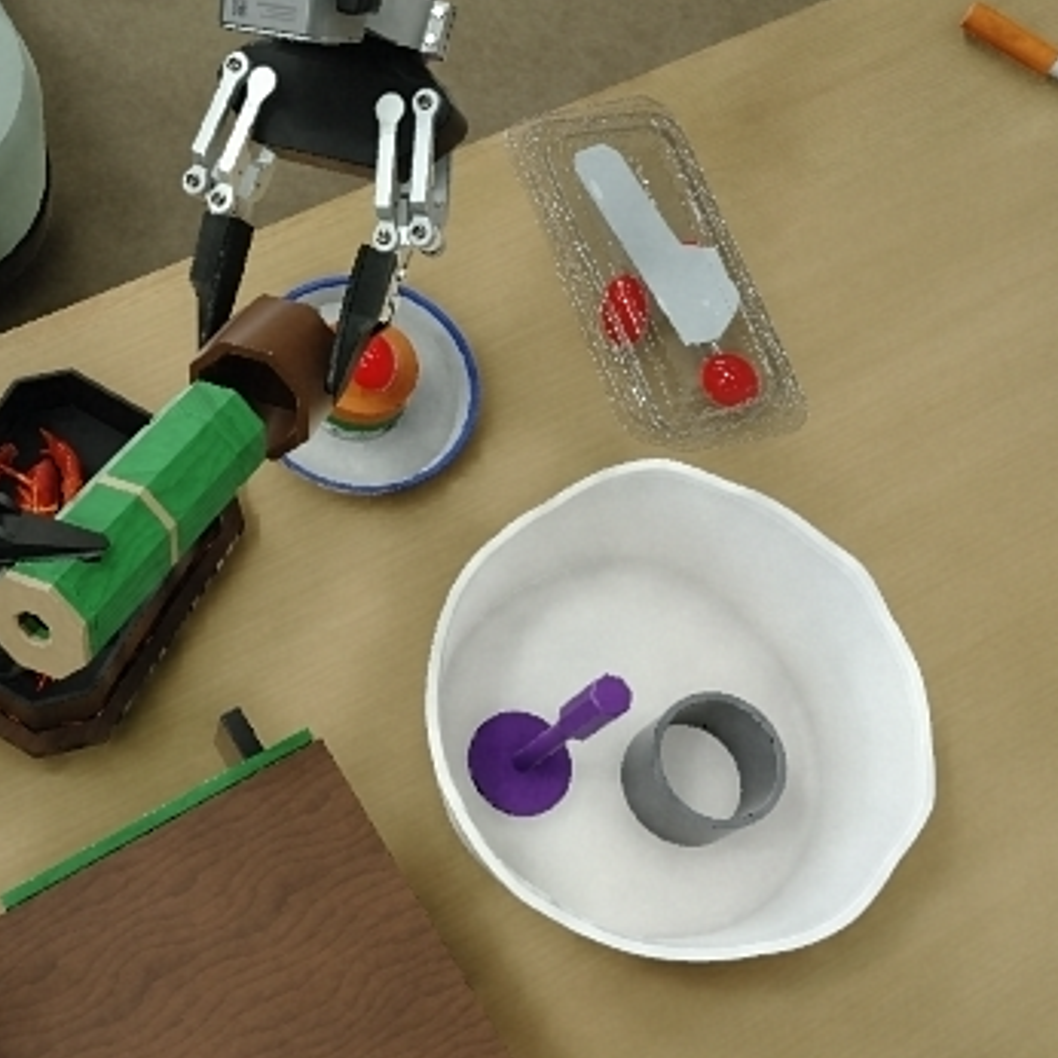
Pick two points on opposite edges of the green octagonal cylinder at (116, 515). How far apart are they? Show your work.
Actual span ≈ 3.9 cm
Opposite edges: (86, 486), (170, 568)
Span in pixels = √((170 − 86)² + (568 − 486)²) = 117 px
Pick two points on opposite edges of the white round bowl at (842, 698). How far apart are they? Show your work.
Actual span ≈ 23.0 cm
Opposite edges: (461, 574), (895, 864)
Span in pixels = √((895 − 461)² + (864 − 574)²) = 522 px
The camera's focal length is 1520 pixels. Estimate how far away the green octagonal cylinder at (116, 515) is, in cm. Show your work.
Distance from the camera = focal length × actual span / span in pixels = 1520 × 3.9 / 117 = 50.7 cm
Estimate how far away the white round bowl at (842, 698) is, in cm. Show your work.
Distance from the camera = focal length × actual span / span in pixels = 1520 × 23.0 / 522 = 67.0 cm
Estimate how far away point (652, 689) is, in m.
0.77
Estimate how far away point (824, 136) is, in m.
0.91
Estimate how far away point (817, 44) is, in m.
0.93
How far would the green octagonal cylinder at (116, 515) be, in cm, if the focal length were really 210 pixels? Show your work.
Distance from the camera = focal length × actual span / span in pixels = 210 × 3.9 / 117 = 7.0 cm
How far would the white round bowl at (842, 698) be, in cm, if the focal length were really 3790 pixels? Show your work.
Distance from the camera = focal length × actual span / span in pixels = 3790 × 23.0 / 522 = 167.0 cm
